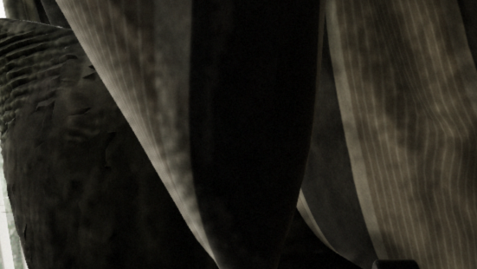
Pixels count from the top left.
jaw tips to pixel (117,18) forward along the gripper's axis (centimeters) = 4
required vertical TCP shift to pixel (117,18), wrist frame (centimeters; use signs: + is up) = 3
